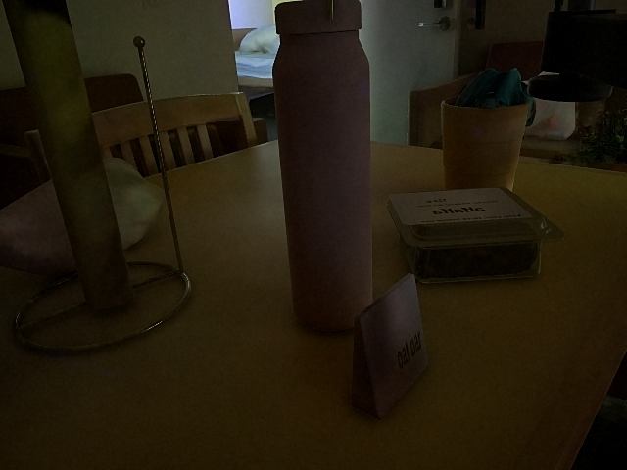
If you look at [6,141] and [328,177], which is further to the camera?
[6,141]

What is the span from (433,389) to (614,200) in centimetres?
46.0

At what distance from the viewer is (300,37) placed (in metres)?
0.325

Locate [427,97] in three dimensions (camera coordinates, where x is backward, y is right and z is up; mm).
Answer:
(-2269, 525, 633)

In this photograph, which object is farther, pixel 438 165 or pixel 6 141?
pixel 6 141

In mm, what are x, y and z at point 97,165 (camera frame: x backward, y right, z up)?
(-411, -180, 58)

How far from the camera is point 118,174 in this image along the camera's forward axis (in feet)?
1.922

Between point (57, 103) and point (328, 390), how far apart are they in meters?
0.296

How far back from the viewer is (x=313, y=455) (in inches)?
11.56

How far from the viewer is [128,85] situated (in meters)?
2.025

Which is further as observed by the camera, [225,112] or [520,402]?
[225,112]

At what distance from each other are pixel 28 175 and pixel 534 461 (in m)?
1.550

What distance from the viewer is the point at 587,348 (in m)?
0.371

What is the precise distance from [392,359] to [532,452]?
0.312ft

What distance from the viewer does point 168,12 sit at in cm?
221.3

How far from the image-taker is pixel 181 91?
2.354 metres

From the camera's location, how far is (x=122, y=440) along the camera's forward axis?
314 millimetres
